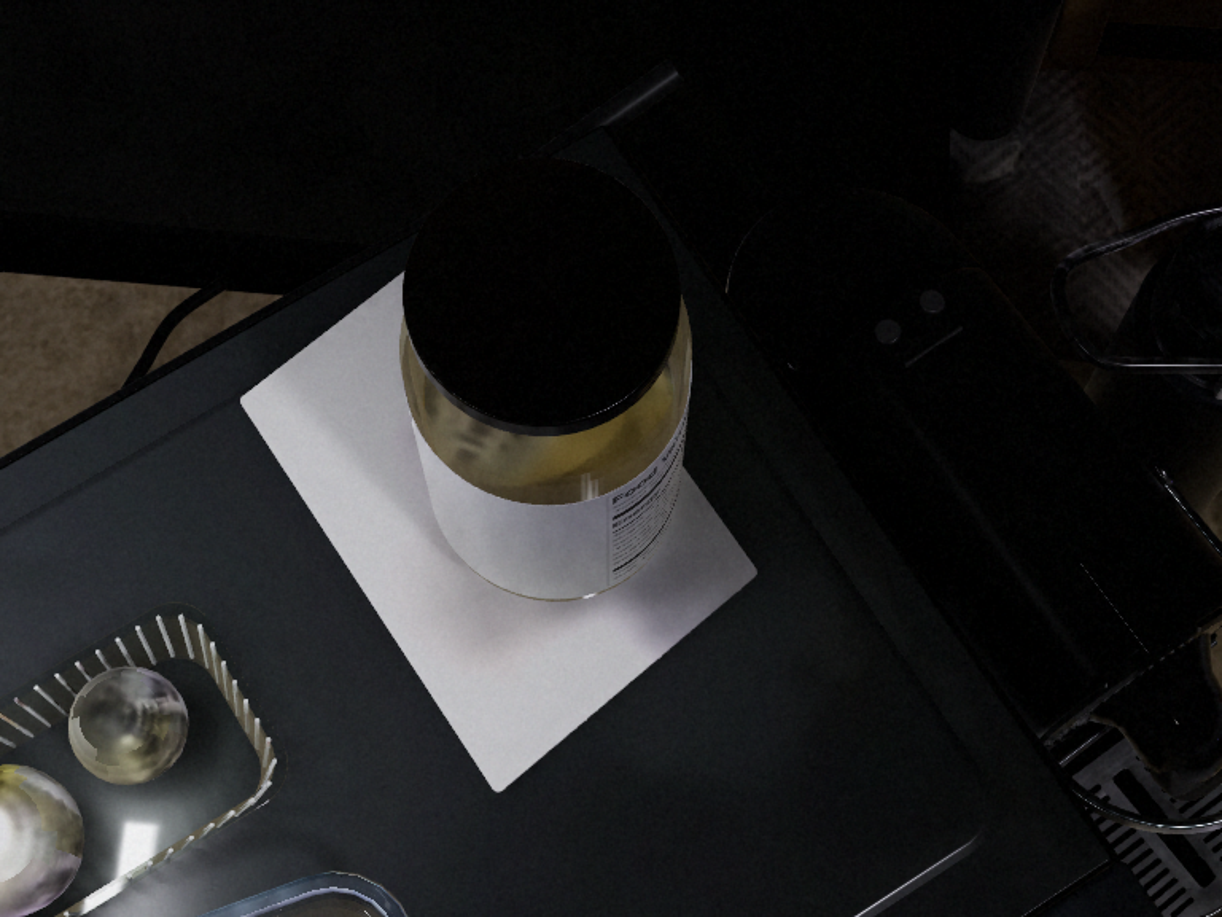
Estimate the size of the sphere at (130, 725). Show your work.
Physical span ~ 3.7 cm
Edge pixels: (68, 725), (187, 725)
Span in pixels = 187 - 68 = 119 px
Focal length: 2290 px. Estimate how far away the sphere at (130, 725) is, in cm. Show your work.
Depth = focal length * physical span / span in pixels = 2290 * 3.7 / 119 = 71.2 cm
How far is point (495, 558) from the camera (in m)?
0.711
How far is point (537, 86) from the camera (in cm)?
118.9
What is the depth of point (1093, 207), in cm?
138.1
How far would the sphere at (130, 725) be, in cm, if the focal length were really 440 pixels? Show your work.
Depth = focal length * physical span / span in pixels = 440 * 3.7 / 119 = 13.7 cm
